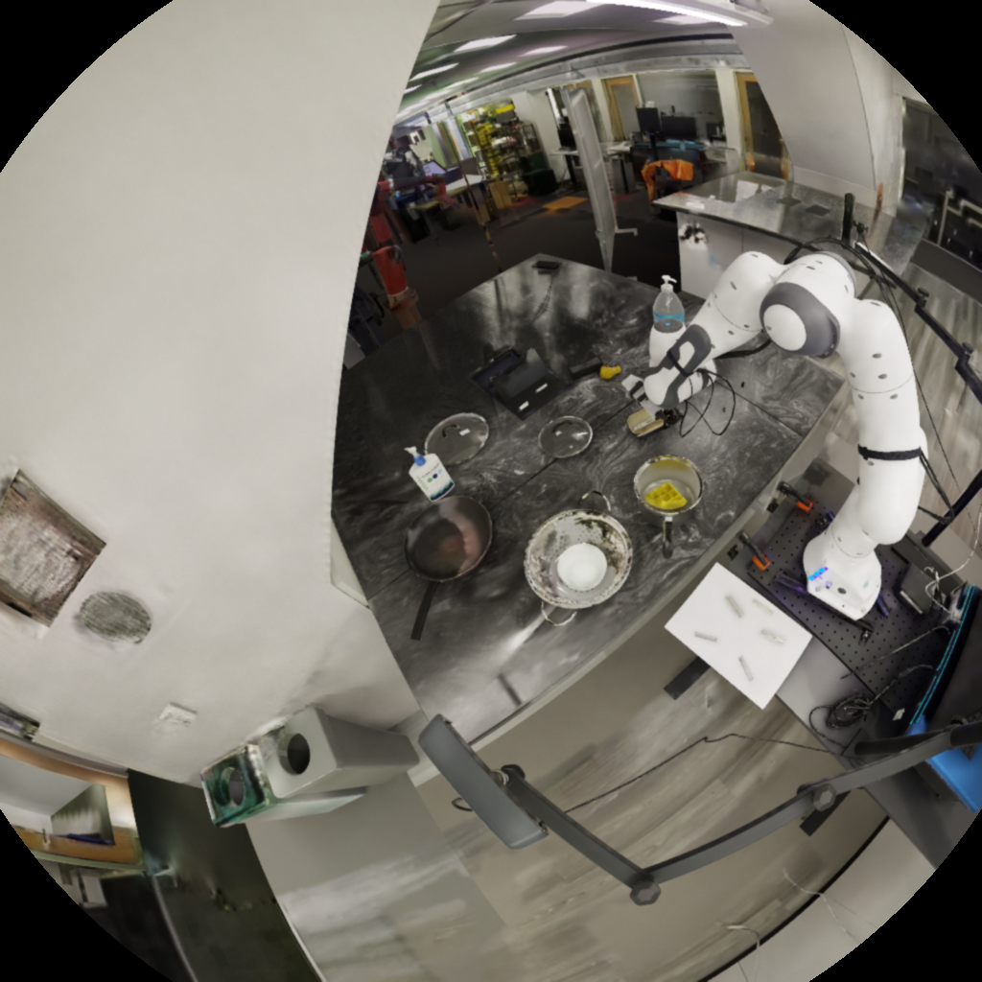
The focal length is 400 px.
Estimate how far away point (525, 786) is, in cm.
39.4
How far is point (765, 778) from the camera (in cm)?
116.2
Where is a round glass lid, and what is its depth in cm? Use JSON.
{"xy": [473, 435], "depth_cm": 132.6}
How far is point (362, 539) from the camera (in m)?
1.258
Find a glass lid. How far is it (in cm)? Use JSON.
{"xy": [567, 429], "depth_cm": 120.6}
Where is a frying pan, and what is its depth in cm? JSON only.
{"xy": [457, 541], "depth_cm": 113.2}
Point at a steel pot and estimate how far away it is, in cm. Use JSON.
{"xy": [688, 472], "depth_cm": 94.9}
